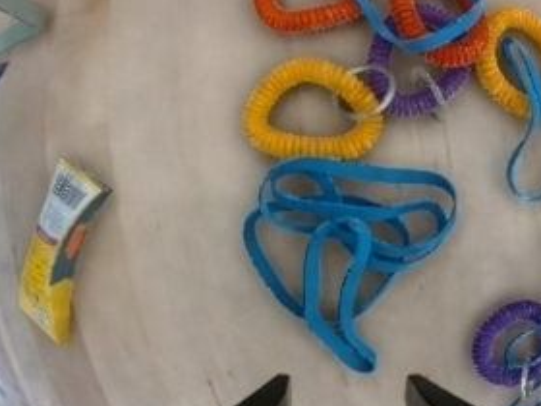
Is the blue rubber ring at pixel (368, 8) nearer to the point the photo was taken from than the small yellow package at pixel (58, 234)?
yes
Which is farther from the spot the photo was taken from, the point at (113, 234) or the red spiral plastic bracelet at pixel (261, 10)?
point at (113, 234)
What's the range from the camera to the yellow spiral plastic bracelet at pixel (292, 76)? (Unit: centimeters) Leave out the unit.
12.6
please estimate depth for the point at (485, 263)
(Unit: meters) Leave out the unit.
0.128
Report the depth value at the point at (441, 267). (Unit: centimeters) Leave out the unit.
13.2
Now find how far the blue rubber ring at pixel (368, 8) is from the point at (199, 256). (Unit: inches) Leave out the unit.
4.9
